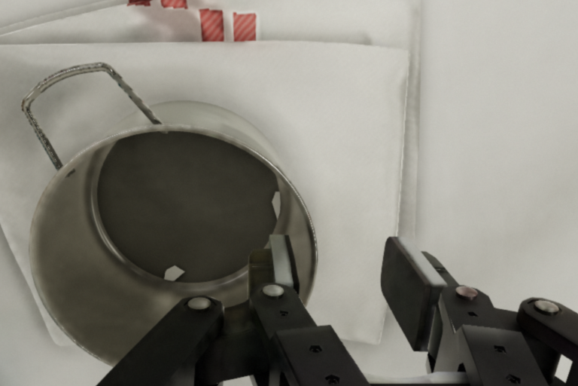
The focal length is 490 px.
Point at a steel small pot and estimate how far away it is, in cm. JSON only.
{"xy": [118, 211], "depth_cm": 21.6}
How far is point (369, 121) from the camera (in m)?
0.208
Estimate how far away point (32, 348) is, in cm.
25.6
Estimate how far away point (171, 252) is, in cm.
22.6
